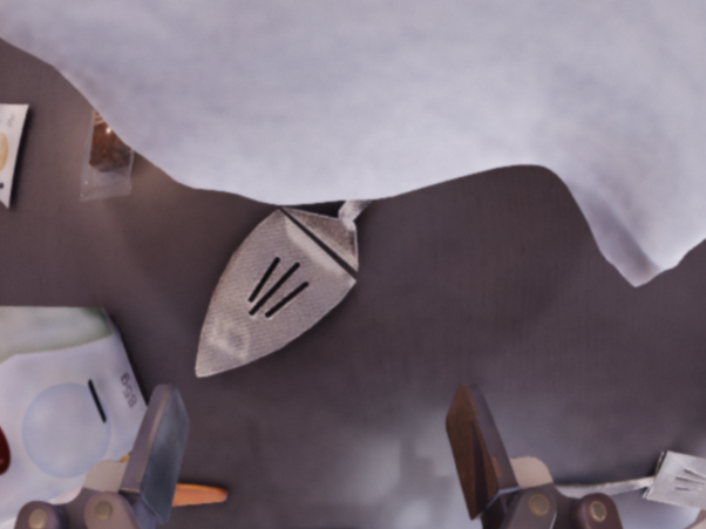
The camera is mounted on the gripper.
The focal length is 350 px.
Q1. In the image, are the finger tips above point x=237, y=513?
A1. Yes.

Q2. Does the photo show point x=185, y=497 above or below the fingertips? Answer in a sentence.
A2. Point x=185, y=497 appears below the fingertips in the photo.

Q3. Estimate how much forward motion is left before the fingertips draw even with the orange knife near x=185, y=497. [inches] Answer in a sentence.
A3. The fingertips would come level with the orange knife near x=185, y=497 after a forward move of 0.8 in.

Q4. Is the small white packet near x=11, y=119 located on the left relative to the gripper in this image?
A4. Yes.

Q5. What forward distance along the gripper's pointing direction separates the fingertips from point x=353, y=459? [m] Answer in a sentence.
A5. In the gripper's forward direction, the gap from the tips to point x=353, y=459 measures 0.034 m.

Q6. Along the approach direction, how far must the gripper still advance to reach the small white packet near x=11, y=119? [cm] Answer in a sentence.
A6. Along where the gripper points, the separation between its tips and the small white packet near x=11, y=119 is 17.8 cm.

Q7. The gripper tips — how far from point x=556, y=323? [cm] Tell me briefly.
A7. Straight-line range from the fingertips to point x=556, y=323: 16.7 cm.

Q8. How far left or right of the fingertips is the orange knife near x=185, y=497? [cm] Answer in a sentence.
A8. Centering the tool tip on the orange knife near x=185, y=497 calls for a sideways translation of 9.6 cm to the left.

